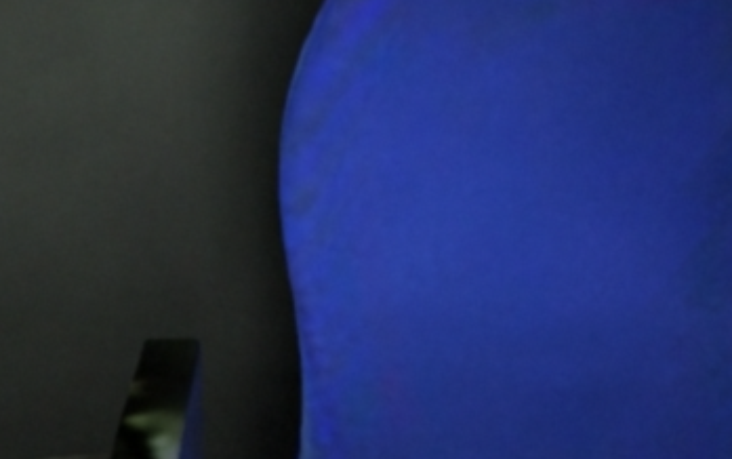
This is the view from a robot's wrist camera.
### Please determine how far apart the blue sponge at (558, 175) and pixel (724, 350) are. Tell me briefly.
~3.8 cm

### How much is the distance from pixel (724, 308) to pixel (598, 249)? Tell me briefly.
Somewhere around 2.1 cm.

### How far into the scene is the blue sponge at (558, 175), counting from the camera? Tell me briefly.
Estimated at 17.0 cm.

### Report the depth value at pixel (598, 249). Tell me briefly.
Around 17.5 cm.

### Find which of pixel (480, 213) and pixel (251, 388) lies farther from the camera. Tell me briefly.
Looks like pixel (251, 388).

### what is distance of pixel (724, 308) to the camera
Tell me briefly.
Close to 18.1 cm.

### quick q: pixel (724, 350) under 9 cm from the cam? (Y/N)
N

